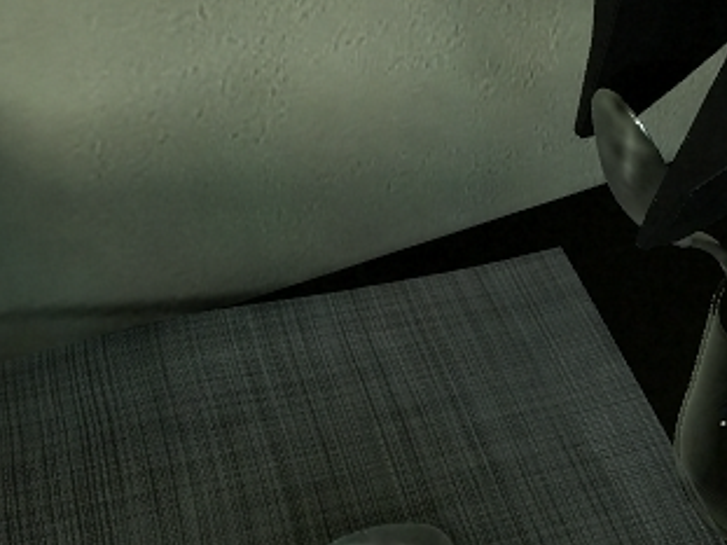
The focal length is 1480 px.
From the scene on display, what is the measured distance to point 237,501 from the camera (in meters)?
0.617

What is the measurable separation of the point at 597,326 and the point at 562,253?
0.056 m

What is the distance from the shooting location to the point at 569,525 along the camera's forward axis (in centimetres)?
59.3

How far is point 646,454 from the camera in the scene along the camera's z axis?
0.618 metres

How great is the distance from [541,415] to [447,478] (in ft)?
0.177

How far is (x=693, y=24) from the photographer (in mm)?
340

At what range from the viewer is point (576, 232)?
29.16 inches

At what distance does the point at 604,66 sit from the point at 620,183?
0.028 metres

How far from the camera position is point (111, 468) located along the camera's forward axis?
637mm

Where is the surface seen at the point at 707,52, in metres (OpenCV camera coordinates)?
(0.082, -0.053, 0.350)

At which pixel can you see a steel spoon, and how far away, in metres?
(632,171), 0.337 metres

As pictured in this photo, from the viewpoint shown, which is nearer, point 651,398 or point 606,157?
point 606,157

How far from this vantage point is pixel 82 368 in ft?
2.252

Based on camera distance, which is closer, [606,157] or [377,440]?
[606,157]

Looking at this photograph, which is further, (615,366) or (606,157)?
(615,366)

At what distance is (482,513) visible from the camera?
601 mm

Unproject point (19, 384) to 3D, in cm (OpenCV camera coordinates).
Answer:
(-15.5, 5.1, 68.1)

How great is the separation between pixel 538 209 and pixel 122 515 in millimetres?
271
